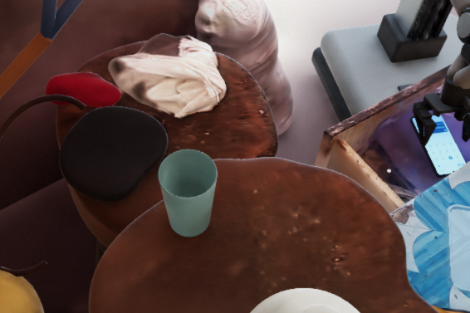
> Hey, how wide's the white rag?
~18.5 cm.
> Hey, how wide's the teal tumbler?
~6.7 cm.
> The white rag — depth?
~124.2 cm.
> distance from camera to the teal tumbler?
~89.5 cm.
